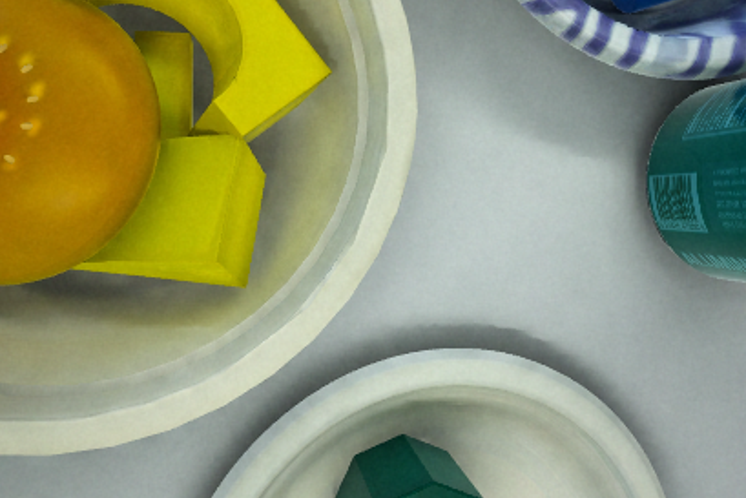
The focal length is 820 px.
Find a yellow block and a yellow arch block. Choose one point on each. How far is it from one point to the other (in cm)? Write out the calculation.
Yellow block: at (172, 221), depth ≈ 19.3 cm
Yellow arch block: at (232, 8), depth ≈ 19.8 cm
Difference across the image ≈ 5.3 cm
Depth difference = 19.8 - 19.3 = 0.5 cm
Total distance = sqrt(difference across the image^2 + depth difference^2) = sqrt(5.3^2 + 0.5^2) = 5.3 cm
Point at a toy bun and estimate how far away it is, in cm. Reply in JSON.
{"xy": [17, 93], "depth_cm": 18.4}
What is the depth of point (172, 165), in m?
0.200
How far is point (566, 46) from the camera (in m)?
0.272
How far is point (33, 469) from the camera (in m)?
0.225
